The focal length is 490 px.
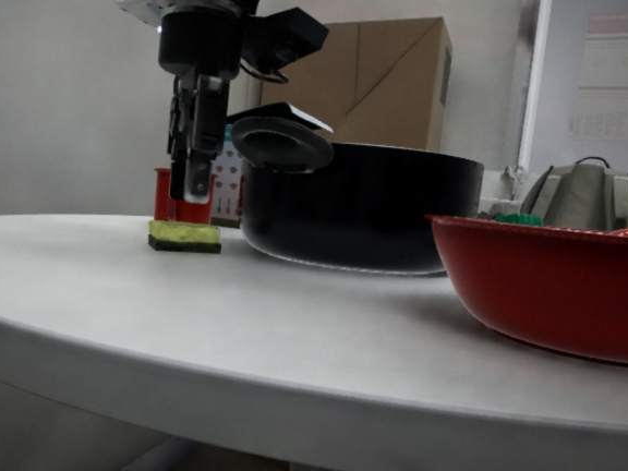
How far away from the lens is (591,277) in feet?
0.644

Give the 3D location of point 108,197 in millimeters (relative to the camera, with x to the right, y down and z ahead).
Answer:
(-459, -84, 1071)

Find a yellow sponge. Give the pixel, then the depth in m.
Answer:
[183,232], 0.435 m

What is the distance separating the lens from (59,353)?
0.565 feet

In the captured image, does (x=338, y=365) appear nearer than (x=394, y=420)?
No

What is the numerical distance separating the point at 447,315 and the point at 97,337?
0.627 ft

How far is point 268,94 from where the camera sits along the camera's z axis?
149.8 cm

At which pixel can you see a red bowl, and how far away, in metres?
[546, 305], 0.211 metres

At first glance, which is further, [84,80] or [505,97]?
[505,97]

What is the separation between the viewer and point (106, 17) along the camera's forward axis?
1.005 m

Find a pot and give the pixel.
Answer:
(288, 170)

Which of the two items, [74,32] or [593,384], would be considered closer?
[593,384]

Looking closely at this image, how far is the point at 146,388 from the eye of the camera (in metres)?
0.163

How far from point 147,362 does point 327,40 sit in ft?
4.583

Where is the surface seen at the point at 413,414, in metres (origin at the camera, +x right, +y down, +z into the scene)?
(0.030, 0.054, 0.151)

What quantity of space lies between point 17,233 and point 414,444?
0.426m

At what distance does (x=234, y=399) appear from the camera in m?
0.156

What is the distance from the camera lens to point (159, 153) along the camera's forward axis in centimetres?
121.3

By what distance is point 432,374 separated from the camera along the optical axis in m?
0.180

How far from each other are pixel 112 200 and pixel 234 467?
871 millimetres
